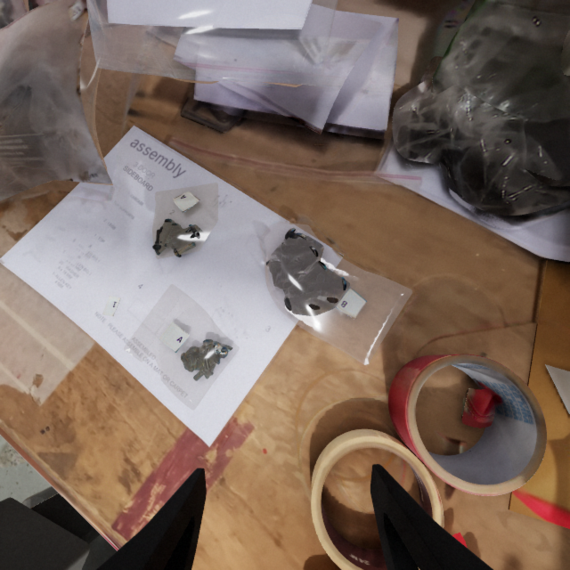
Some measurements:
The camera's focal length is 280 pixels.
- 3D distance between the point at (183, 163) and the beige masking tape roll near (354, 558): 40 centimeters
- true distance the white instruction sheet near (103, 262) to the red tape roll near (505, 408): 39 centimeters
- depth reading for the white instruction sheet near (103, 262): 30 centimeters
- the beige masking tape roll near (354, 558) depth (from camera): 21 centimeters
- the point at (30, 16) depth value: 31 centimeters
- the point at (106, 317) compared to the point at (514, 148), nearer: the point at (514, 148)
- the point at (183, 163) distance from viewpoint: 32 centimeters
